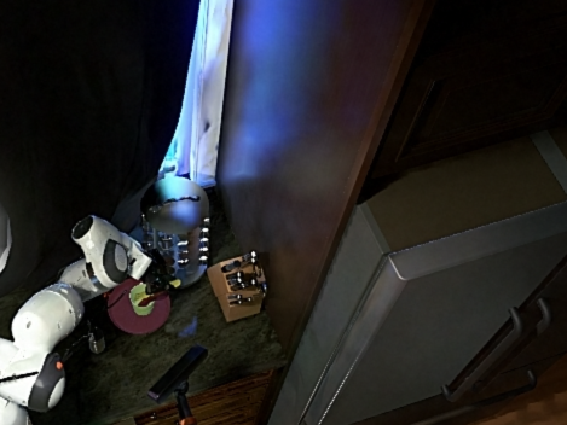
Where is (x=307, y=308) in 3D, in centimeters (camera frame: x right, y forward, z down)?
(5.9, 217.2, 24.5)

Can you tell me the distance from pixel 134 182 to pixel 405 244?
2.978 feet

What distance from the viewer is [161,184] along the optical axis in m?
2.330

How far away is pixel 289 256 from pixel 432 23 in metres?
0.880

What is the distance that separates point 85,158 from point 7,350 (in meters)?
0.814

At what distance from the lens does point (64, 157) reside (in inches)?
89.60

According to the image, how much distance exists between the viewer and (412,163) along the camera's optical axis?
1726 millimetres

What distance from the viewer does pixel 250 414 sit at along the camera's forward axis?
9.396ft

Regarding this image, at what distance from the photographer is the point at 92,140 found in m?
2.287

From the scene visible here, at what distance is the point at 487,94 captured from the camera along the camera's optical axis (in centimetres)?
161.4

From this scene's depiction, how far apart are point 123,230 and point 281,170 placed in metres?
0.661

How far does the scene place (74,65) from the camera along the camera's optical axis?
200.5 cm

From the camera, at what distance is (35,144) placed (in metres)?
2.193

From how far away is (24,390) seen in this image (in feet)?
5.304

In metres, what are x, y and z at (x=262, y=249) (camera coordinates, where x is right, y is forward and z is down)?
(-0.061, 2.409, 0.105)

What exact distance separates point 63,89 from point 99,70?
4.66 inches

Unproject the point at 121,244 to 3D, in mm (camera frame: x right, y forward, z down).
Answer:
(-395, 2042, 77)
